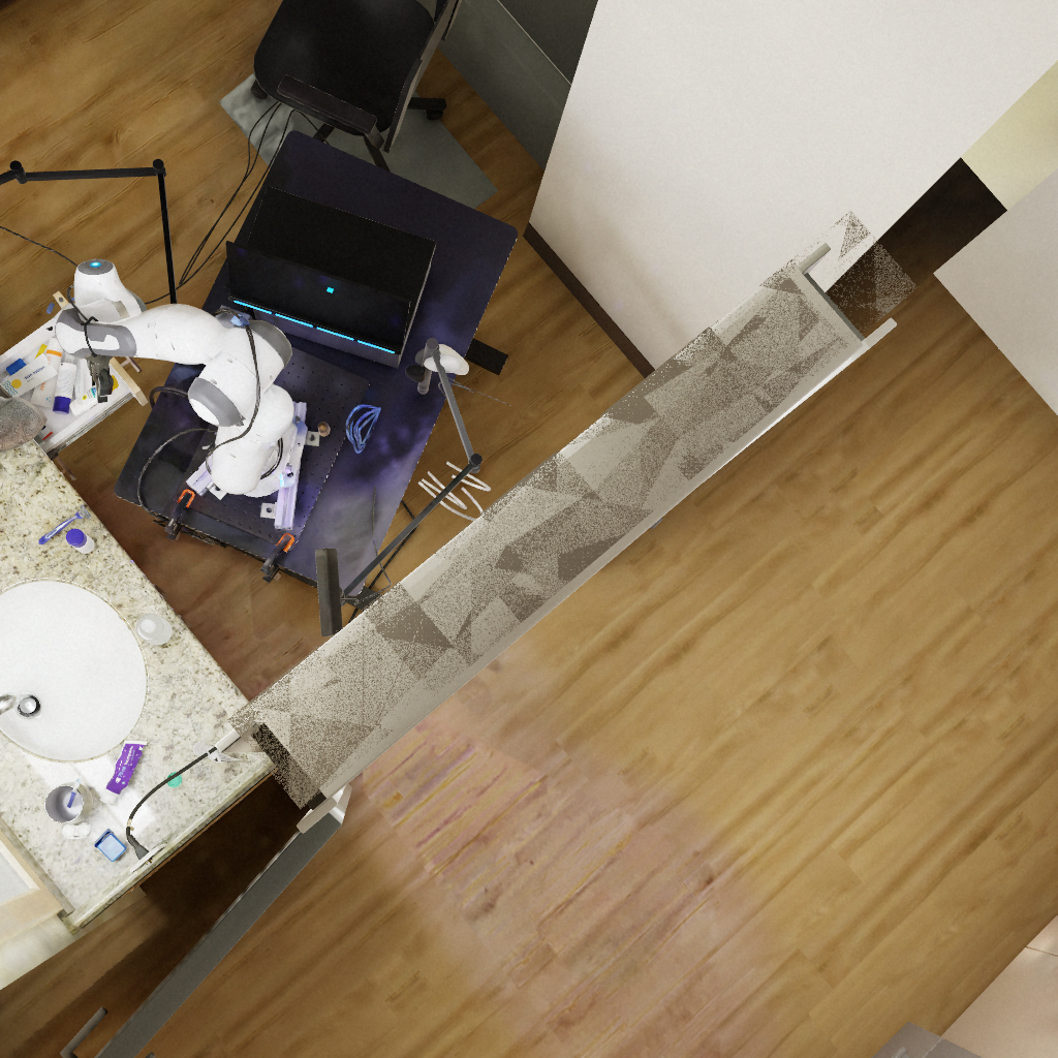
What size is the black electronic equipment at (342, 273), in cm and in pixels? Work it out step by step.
Physical size ≈ 41.8 cm
Opposite edges: (247, 242), (418, 298)
Size in pixels = sqrt((418 - 247)^2 + (298 - 242)^2) = 180 px
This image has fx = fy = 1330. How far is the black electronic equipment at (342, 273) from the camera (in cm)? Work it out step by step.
Distance = focal length * physical size / size in pixels = 1330 * 41.8 / 180 = 308.9 cm
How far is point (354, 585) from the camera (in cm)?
276.5
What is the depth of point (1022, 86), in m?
2.002
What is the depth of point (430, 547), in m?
3.896
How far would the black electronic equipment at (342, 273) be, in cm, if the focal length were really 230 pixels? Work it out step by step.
Distance = focal length * physical size / size in pixels = 230 * 41.8 / 180 = 53.4 cm
